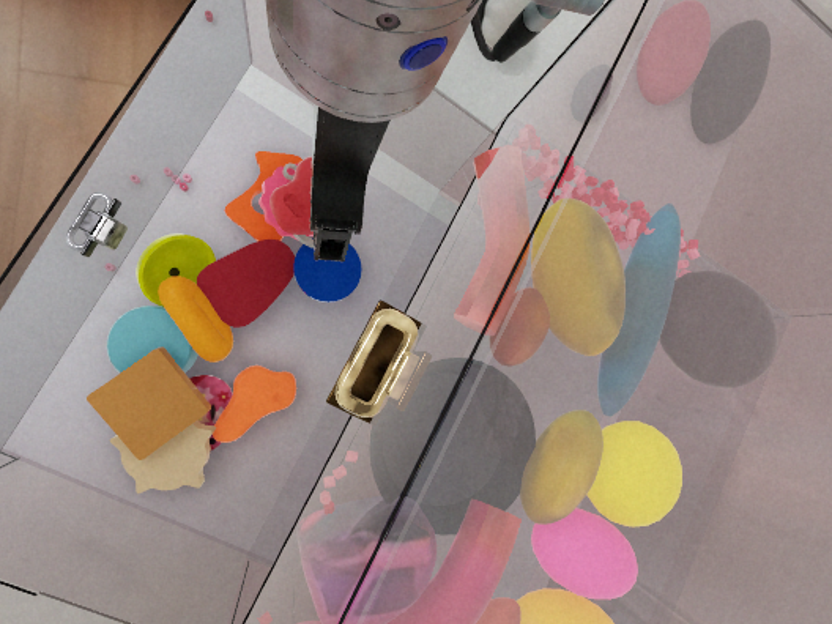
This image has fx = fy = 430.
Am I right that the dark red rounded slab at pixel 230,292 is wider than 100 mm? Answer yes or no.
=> No.
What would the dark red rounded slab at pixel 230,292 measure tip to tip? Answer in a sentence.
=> Measured end to end, the dark red rounded slab at pixel 230,292 is approximately 67 mm.
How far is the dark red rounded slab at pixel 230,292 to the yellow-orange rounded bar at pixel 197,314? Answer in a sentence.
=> As the crow flies, the dark red rounded slab at pixel 230,292 to the yellow-orange rounded bar at pixel 197,314 is 28 mm.
